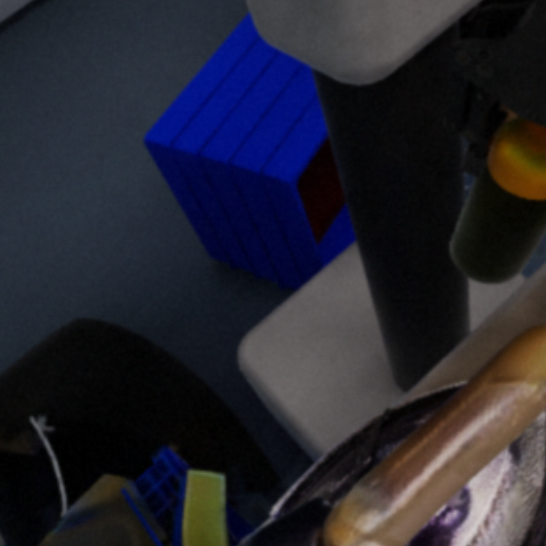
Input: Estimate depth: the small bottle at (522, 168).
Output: Roughly 27.4 cm from the viewpoint.
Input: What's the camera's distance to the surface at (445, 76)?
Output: Its depth is about 54.1 cm.
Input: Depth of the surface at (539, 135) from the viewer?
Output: Somewhere near 27.9 cm.
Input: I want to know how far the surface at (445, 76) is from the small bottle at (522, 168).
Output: Close to 29.7 cm.
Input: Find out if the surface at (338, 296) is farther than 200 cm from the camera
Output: no
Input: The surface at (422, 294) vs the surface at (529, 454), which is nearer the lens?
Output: The surface at (529, 454), by the look of it.
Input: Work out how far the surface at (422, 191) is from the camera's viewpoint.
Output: That's 63.5 cm.
